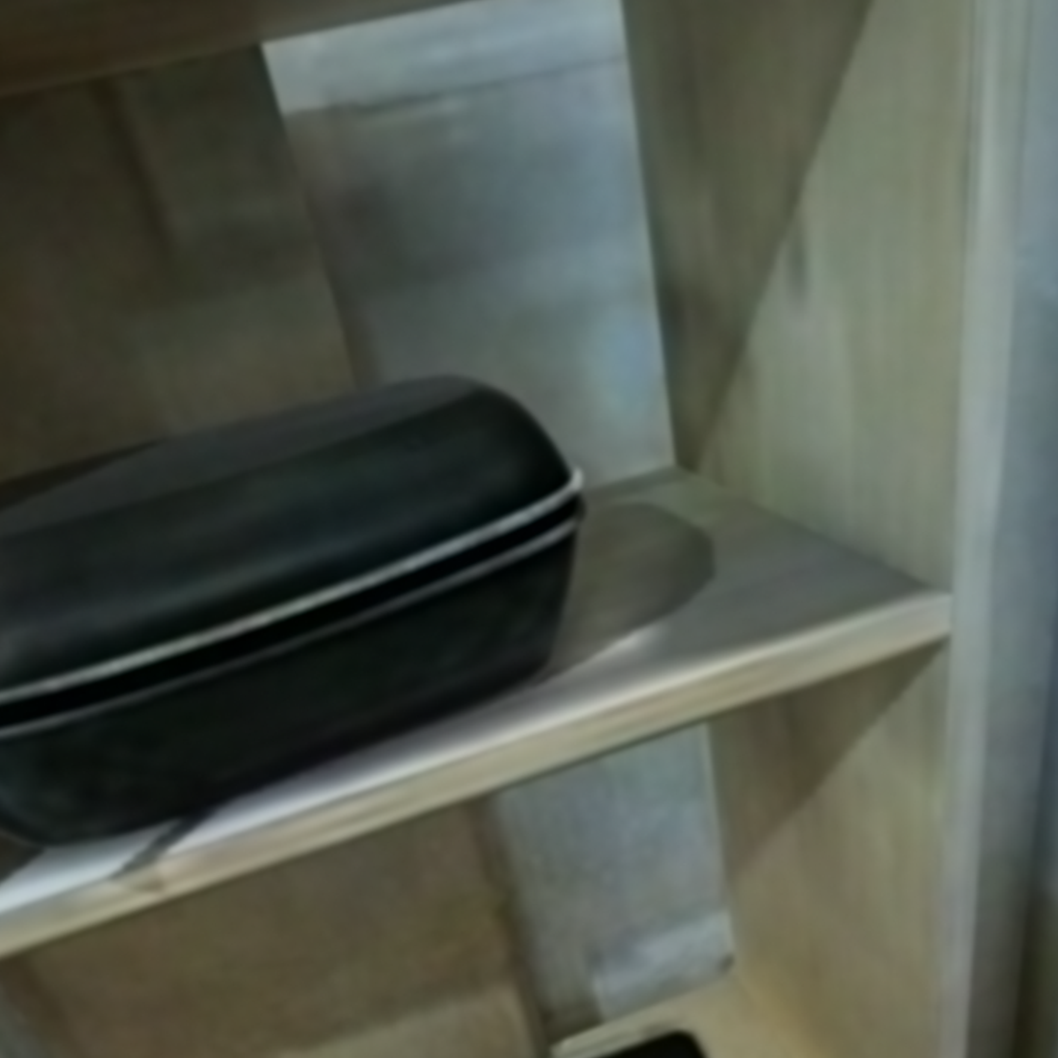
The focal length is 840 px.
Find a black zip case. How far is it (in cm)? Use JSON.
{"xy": [210, 602], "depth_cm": 25.4}
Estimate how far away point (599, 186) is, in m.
0.504
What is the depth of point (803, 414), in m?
0.381
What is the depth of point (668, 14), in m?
0.388
